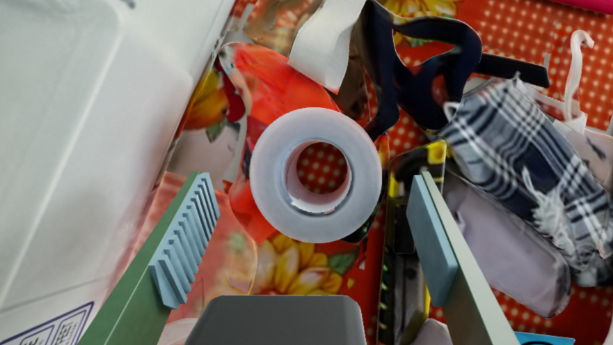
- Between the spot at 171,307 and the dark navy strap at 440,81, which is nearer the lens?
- the spot at 171,307
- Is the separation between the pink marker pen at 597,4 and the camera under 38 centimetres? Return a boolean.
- true
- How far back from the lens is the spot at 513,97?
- 18.6 centimetres
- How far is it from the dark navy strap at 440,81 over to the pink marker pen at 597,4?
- 11.6 centimetres
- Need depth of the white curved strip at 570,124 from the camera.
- 18.2 centimetres
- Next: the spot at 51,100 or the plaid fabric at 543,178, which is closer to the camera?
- the spot at 51,100
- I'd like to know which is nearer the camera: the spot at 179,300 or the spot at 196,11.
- the spot at 179,300
